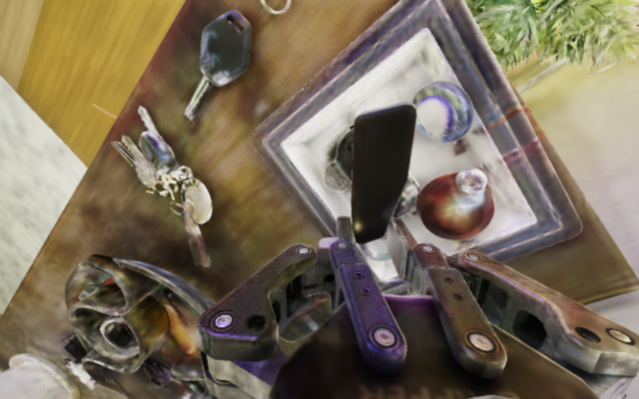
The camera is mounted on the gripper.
- ok so the bluish-purple ring at (436, 105) and the dark grey car key at (221, 41), which one is further away from the camera in this shot
A. the bluish-purple ring
B. the dark grey car key
- B
- What depth does the camera see the reddish-brown sphere at (469, 204) at?
A. 27.1 cm
B. 15.6 cm
- B
- Quick one: depth of the spot at pixel (236, 271)?
A. 13.3 cm
B. 27.7 cm
- B
- Which is the more faraway one, the spot at pixel (88, 146) or the black tapered slab at (375, 190)?
A. the black tapered slab at (375, 190)
B. the spot at pixel (88, 146)
- B
- Tell me the distance from the viewpoint to the spot at pixel (622, 172).
A. 105.4 cm
B. 209.5 cm
C. 26.6 cm
D. 53.0 cm
- C
- Please compare the spot at pixel (199, 52) and the spot at pixel (613, 205) and say which is nearer to the camera.
A. the spot at pixel (613, 205)
B. the spot at pixel (199, 52)
- B
